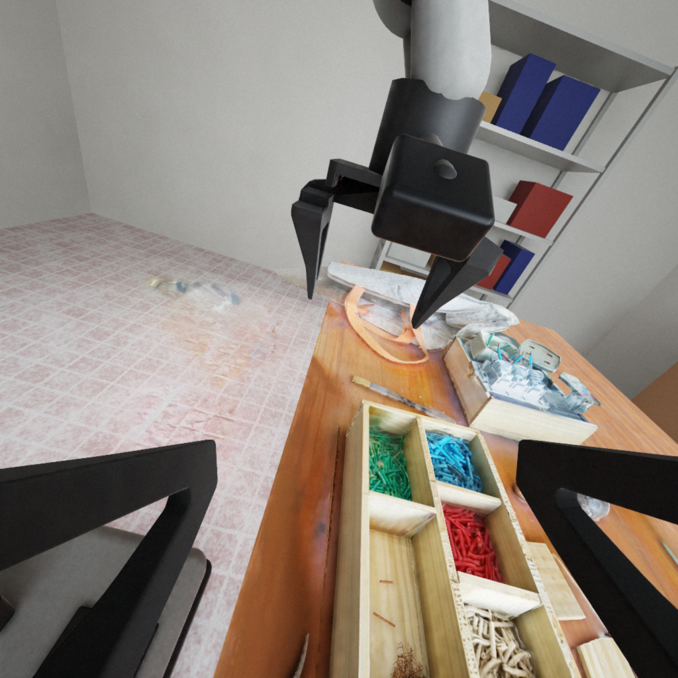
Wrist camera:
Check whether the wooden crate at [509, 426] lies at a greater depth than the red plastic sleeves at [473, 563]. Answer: Yes.
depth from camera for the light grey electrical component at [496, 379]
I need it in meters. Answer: 0.393
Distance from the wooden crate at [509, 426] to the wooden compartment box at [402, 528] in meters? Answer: 0.249
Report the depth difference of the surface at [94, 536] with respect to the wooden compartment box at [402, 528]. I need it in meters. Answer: 0.381
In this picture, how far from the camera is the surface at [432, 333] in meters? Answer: 0.572
